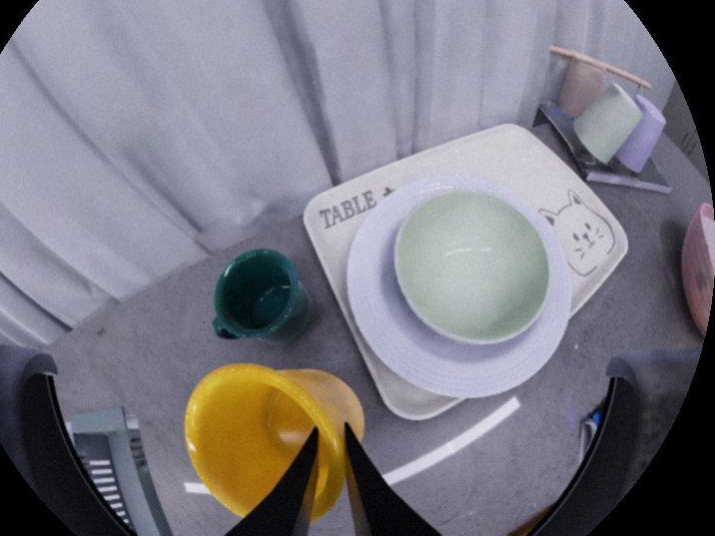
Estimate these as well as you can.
**Give the vertical distance between the gripper's pointing direction and the green bowl located at x=456, y=245 in the hand-mounted camera view. A rough figure will do.**
4 cm up

**from the fingertips, is the dark green mug located at x=255, y=303 under 12 cm away**
No

**Is the green bowl located at x=456, y=245 leftward or rightward of the gripper?**
Right

**Along the tool's pointing axis, how far past the tip is the green bowl located at x=456, y=245? A rough figure will do.**
About 17 cm

